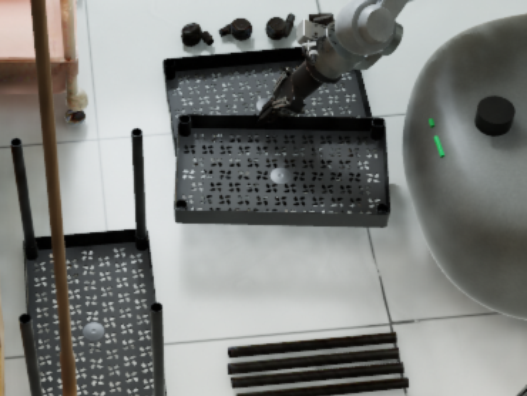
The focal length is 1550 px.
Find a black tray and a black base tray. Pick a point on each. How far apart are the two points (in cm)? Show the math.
Black tray: pixel (381, 220), depth ≈ 259.6 cm
Black base tray: pixel (120, 238), depth ≈ 267.6 cm
Gap in the image plane ≈ 44.0 cm
Depth gap = 267.6 - 259.6 = 8.0 cm
Total distance = √(gap in the image plane² + depth gap²) = √(44.0² + 8.0²) = 44.7 cm
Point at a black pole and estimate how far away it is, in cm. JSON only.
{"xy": [158, 391], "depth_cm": 241.2}
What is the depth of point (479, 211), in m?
2.422
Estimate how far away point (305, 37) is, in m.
2.531
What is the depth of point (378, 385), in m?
2.490
